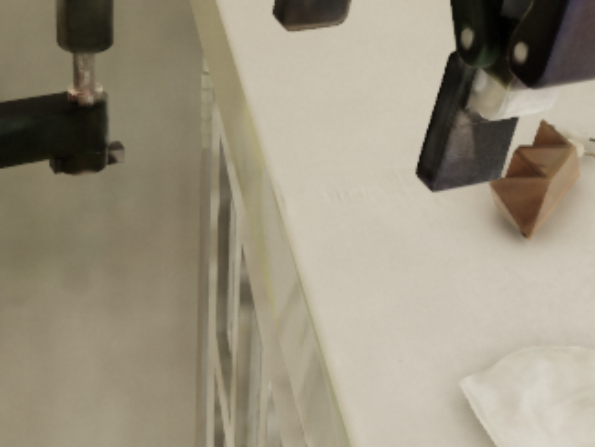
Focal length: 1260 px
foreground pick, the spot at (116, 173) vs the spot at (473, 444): the spot at (473, 444)
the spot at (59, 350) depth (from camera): 110 cm
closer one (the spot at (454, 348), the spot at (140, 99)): the spot at (454, 348)
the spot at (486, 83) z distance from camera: 28 cm
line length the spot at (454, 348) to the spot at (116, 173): 60 cm
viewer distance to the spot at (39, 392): 112 cm
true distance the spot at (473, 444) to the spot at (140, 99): 62 cm
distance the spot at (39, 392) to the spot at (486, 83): 90 cm
